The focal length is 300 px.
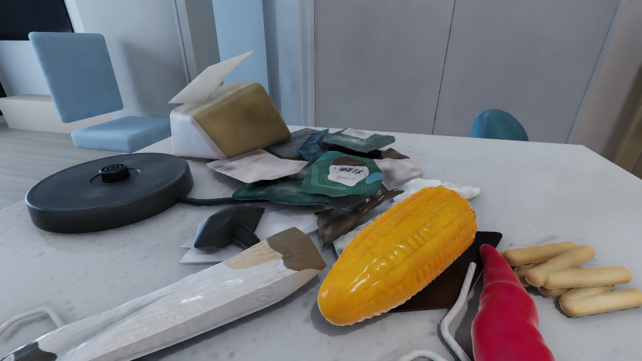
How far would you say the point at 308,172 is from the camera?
275 millimetres

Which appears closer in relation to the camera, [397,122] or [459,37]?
[459,37]

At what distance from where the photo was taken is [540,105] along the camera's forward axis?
3.295ft

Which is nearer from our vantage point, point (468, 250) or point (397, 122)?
point (468, 250)

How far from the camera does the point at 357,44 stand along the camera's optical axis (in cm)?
105.8

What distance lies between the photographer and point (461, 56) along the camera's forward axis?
999mm

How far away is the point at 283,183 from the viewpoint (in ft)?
0.890

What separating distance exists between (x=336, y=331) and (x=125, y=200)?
7.66 inches

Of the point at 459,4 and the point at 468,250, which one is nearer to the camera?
the point at 468,250

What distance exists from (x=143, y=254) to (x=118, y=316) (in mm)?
89

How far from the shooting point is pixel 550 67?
95.3 cm

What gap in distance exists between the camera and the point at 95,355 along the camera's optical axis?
11.6 cm

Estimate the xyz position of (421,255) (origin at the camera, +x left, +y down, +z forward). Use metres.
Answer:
(-0.051, 0.038, 0.150)

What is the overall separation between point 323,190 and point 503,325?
0.153 metres

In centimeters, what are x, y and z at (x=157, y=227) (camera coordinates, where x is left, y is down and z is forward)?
(13.0, 3.8, 23.5)

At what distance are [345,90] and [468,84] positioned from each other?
0.433 m

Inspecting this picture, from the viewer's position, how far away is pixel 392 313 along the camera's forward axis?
0.162 meters
